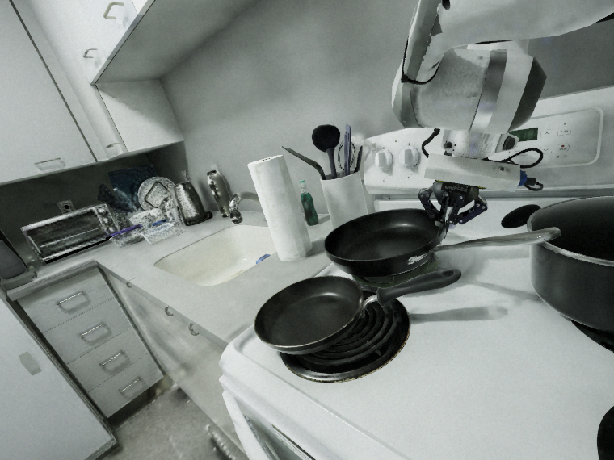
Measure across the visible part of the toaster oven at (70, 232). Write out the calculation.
Real size ≈ 24.7 cm
Edge pixels: (63, 213), (78, 252)
Size in pixels = sqrt((78 - 63)^2 + (252 - 213)^2) = 42 px
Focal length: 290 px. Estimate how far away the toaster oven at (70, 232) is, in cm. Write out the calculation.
Depth = focal length * real size / size in pixels = 290 * 24.7 / 42 = 170.5 cm
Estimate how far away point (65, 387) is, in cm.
129.8
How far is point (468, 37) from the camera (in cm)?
22.5
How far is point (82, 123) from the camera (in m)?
1.532
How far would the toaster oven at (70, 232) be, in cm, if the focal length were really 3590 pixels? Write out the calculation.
Depth = focal length * real size / size in pixels = 3590 * 24.7 / 42 = 2111.3 cm
